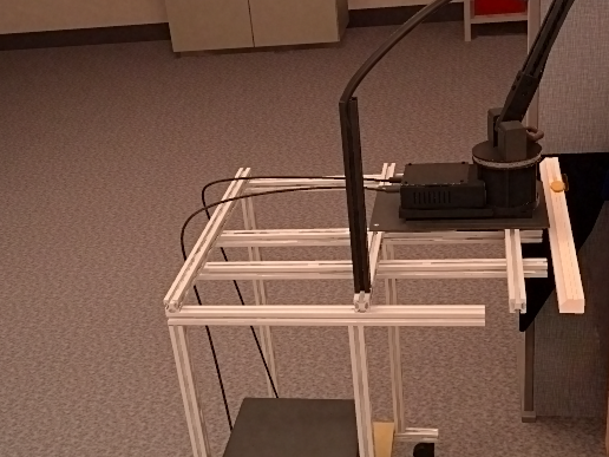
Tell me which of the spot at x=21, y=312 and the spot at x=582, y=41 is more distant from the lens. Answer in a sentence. Of the spot at x=21, y=312 and the spot at x=582, y=41, the one with the larger depth is the spot at x=21, y=312.
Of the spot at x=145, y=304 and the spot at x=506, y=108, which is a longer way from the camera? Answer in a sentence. Of the pair the spot at x=145, y=304 and the spot at x=506, y=108, the one farther out is the spot at x=145, y=304.
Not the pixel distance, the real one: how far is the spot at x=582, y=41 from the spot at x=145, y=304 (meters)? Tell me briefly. Straight-line distance, the spot at x=582, y=41 to the spot at x=145, y=304: 1.43m.
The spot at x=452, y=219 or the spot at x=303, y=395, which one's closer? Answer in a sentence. Of the spot at x=303, y=395 and the spot at x=452, y=219, nearest the camera position is the spot at x=452, y=219.
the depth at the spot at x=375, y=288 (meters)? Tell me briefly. The depth of the spot at x=375, y=288 is 2.48m.
